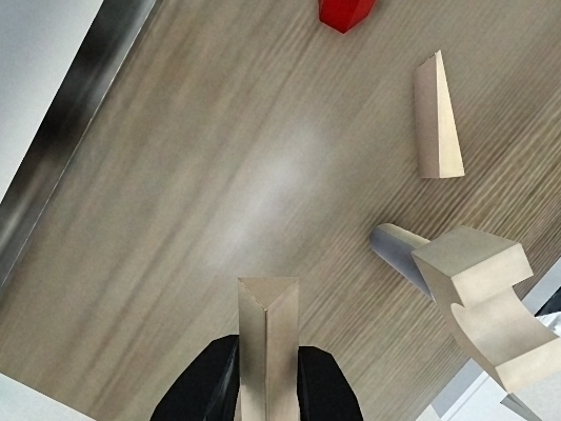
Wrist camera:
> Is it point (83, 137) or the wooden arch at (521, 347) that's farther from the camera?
Point (83, 137).
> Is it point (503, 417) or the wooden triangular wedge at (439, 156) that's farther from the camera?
Point (503, 417).
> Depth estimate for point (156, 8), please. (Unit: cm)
18.1 cm.
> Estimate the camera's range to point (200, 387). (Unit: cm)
6.7 cm.
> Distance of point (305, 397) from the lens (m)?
0.069 m.
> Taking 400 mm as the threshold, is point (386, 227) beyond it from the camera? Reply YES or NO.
NO.
